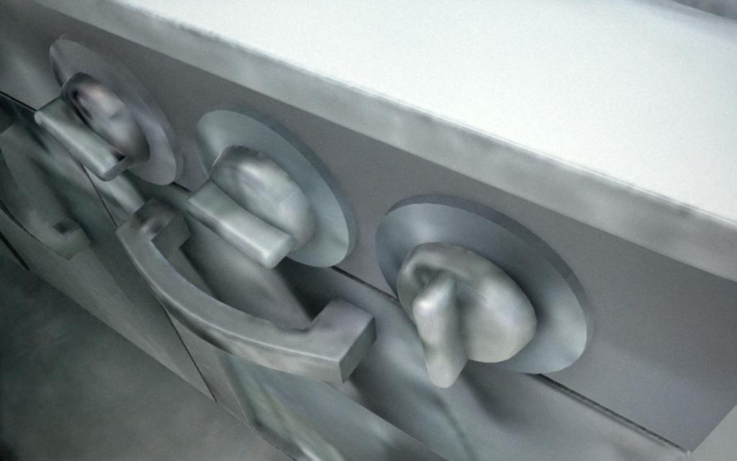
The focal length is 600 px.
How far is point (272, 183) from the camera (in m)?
0.16
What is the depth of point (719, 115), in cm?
10.5
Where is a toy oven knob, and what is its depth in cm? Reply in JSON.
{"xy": [471, 306], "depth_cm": 14.0}
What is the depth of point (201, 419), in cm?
54.7
